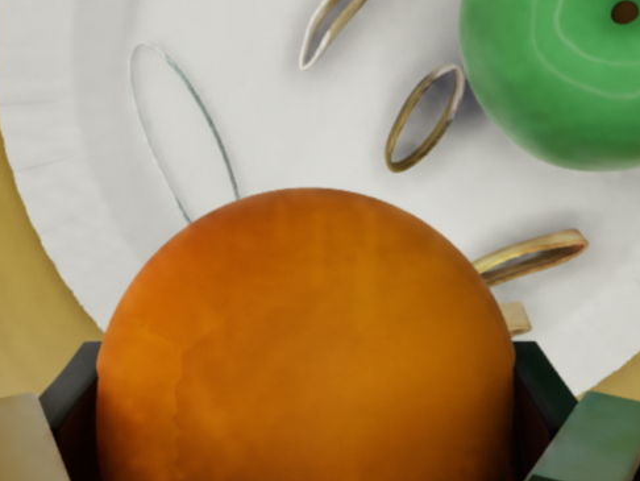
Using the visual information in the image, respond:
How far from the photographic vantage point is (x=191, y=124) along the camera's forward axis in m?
0.267

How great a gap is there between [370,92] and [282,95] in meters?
0.027

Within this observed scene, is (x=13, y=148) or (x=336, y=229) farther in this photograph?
(x=13, y=148)

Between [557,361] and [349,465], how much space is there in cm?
16.6

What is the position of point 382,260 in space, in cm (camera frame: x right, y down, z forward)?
(0.9, 0.3, 12.9)

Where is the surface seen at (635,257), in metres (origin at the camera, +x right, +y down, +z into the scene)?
(0.096, 0.005, 0.266)

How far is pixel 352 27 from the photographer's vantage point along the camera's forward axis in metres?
0.261

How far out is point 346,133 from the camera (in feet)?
0.879

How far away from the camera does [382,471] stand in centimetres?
12.4

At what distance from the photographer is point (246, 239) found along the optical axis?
130 millimetres

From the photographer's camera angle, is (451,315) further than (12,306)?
No

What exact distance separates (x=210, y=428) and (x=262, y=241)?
0.028 meters

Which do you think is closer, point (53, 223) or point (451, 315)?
point (451, 315)

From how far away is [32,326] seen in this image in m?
0.284

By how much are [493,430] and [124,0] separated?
0.177m

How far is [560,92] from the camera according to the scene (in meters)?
0.199

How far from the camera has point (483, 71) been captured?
21.5cm
